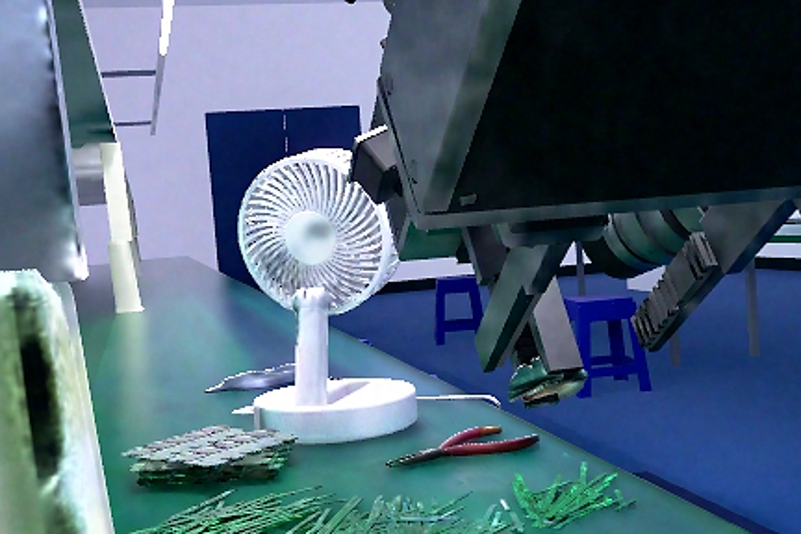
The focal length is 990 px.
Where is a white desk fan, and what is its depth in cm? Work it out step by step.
Location: (308, 243)
Edge pixels: (324, 148), (324, 443)
Apparent size = 443 − 148 = 295 px
Real size ≈ 26.0 cm
Distance from the camera = focal length × real size ÷ apparent size = 990 × 26.0 ÷ 295 = 87.3 cm
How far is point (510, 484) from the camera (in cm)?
67.9
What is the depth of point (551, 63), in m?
0.18
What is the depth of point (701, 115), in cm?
20.3
